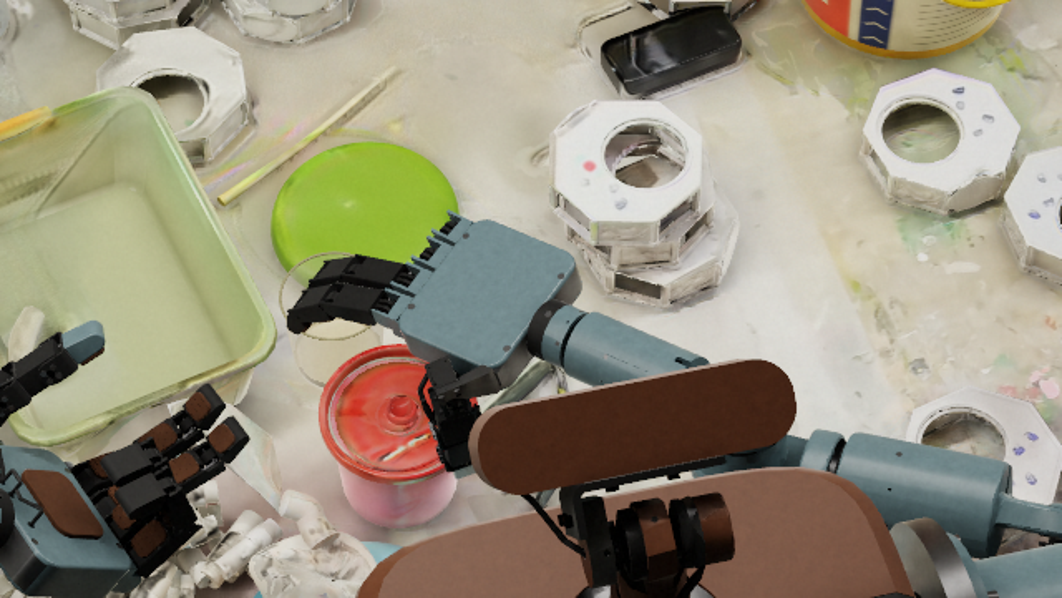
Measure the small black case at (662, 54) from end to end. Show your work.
Real size ≈ 11.3 cm
Edges: (607, 75), (735, 28)
Size in the image = √((735 − 607)² + (75 − 28)²) = 136 px
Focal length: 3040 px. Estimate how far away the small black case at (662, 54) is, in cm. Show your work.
Distance = focal length × real size / size in the image = 3040 × 11.3 / 136 = 252.6 cm
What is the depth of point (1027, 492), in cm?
224.4
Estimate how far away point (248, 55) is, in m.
2.526
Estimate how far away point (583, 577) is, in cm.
157.8
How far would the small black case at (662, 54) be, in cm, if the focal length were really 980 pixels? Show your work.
Distance = focal length × real size / size in the image = 980 × 11.3 / 136 = 81.4 cm
